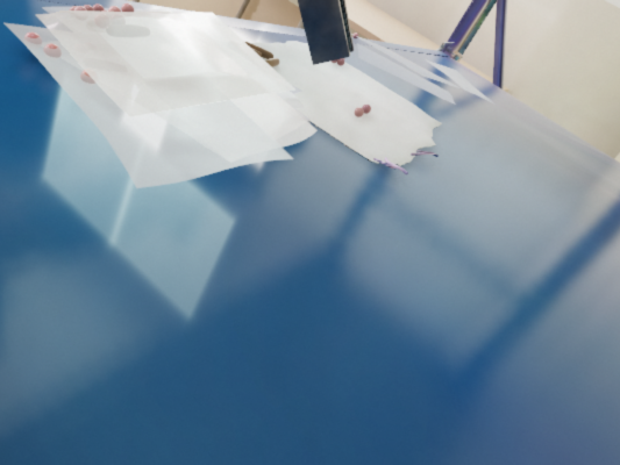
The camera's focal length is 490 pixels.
The 3D distance between the translucent bag near [184, 45] and the surface at [57, 166] comes to 9.2 cm.
The 3D distance between the empty clear bag near [370, 56] and the surface at [457, 244] comes to 32.3 cm.
The 3D distance between the surface at [68, 305] and the surface at [506, 359] comes to 14.7 cm.
The 3D distance between the surface at [233, 255] and the surface at [361, 16] comes to 140.1 cm.
The empty clear bag near [370, 56] is at a depth of 50.6 cm.
The range from the camera to the surface at [506, 359] is 18.1 cm.
Of the surface at [233, 255] and the surface at [457, 244], the lower depth value goes to the surface at [233, 255].
The scene depth at the translucent bag near [184, 45] is 21.7 cm.
